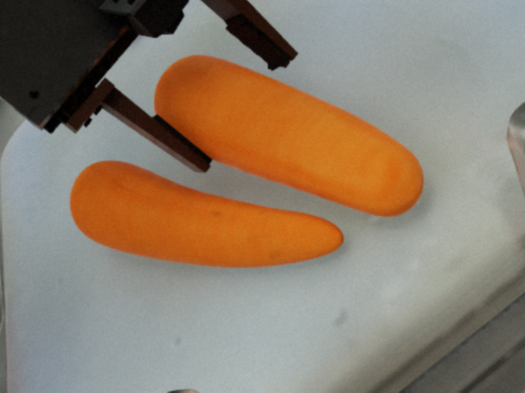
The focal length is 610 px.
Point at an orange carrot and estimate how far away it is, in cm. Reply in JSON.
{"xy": [389, 179], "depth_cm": 22.8}
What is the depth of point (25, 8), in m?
0.27
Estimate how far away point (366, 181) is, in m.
0.23
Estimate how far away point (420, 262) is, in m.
0.23
